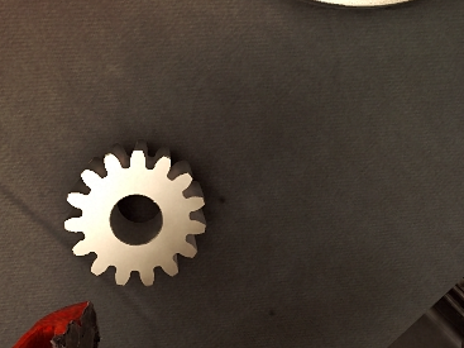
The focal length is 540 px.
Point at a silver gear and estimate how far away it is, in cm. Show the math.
Position in the image: (128, 249)
Opposite edges: (96, 255), (188, 163)
Span in pixels = sqrt((188 - 96)^2 + (255 - 163)^2) = 130 px
Real span ≈ 4.0 cm
Distance = focal length * real span / span in pixels = 540 * 4.0 / 130 = 16.6 cm
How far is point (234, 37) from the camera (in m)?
0.18
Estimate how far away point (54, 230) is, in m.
0.18
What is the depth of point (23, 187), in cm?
18.1
